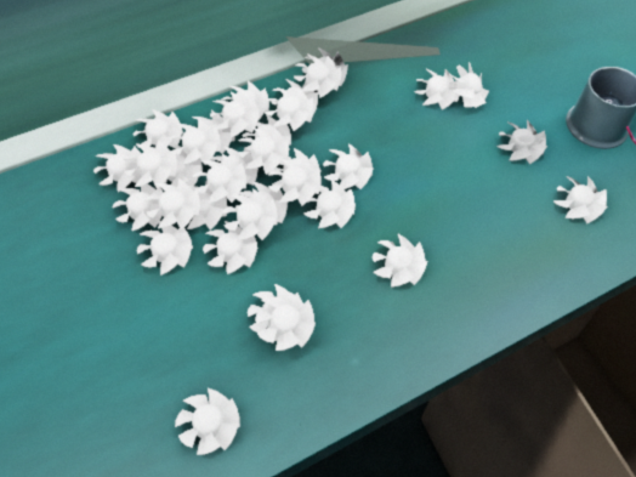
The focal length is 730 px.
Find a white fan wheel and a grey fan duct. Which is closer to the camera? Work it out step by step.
White fan wheel: pixel (227, 180), depth ≈ 61.7 cm
Grey fan duct: pixel (617, 90), depth ≈ 70.1 cm
Compare the depths: 61.7 < 70.1
Closer to the camera: white fan wheel
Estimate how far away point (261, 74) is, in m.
0.73
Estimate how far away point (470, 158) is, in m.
0.68
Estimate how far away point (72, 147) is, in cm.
67.1
